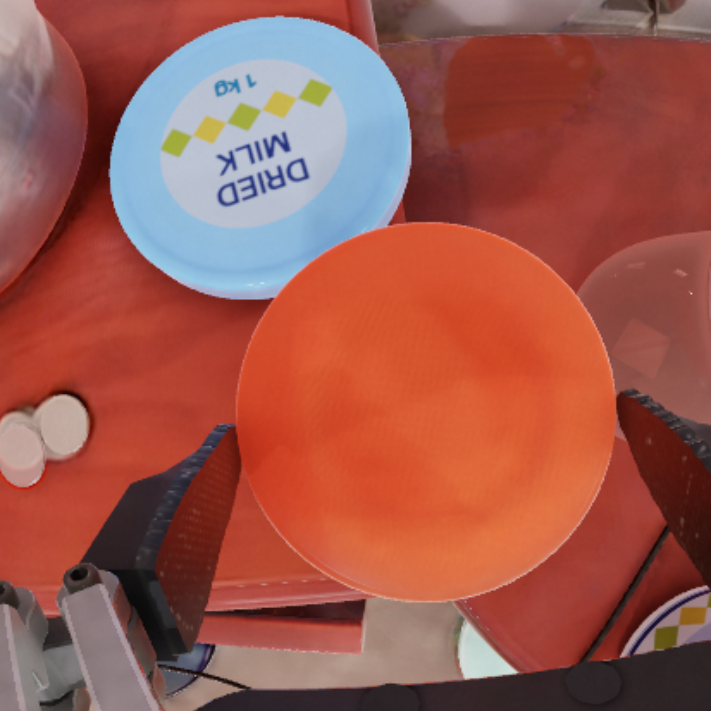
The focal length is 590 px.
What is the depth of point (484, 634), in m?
0.36
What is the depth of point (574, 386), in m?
0.12
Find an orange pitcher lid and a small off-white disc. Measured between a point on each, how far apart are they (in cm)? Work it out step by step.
Orange pitcher lid: at (419, 352), depth ≈ 12.7 cm
Small off-white disc: at (61, 434), depth ≈ 21.3 cm
Offset across the image ≈ 13.8 cm
Depth offset = 21.3 − 12.7 = 8.6 cm
Distance = √(offset across the image² + depth offset²) = √(13.8² + 8.6²) = 16.3 cm
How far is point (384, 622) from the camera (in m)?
1.06
